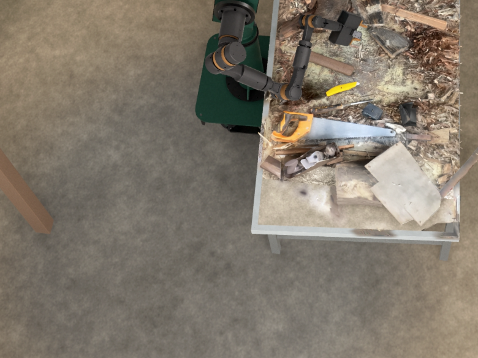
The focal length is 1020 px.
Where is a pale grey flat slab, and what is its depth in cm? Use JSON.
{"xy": [396, 169], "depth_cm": 409.9}
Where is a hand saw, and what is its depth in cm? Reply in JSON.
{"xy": [309, 131], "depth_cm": 425.0}
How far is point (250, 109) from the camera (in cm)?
486.7
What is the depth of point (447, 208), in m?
4.075
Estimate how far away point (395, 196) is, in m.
4.044
